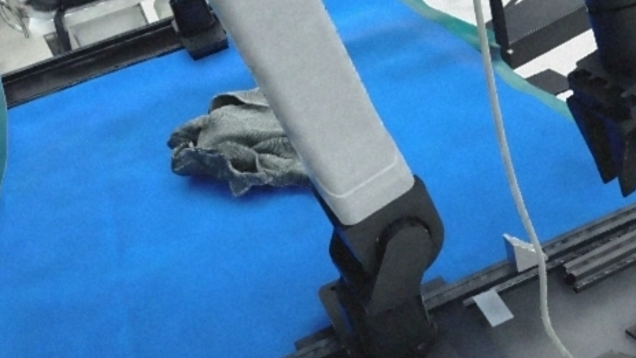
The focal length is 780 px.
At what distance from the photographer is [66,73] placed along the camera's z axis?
148.0cm

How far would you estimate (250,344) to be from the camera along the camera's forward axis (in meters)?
0.692

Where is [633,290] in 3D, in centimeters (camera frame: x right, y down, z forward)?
(26.0, 9.1, 61.8)

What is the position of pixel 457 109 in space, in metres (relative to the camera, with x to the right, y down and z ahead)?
(0.172, -0.086, 0.956)

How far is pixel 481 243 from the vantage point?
0.717m

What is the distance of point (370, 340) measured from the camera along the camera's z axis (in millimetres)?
567

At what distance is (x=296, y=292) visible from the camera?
0.738 m

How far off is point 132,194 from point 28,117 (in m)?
0.404

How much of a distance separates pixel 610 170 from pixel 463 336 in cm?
18.1

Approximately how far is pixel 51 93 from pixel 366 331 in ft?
3.105

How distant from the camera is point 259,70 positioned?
0.456 metres

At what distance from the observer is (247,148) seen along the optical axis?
0.921 m

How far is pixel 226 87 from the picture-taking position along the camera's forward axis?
1.209m

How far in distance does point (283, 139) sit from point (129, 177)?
9.13 inches

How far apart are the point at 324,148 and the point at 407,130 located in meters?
0.471

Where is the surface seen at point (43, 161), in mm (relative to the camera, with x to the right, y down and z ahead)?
(-385, -24, 1160)

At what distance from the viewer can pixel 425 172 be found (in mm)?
853
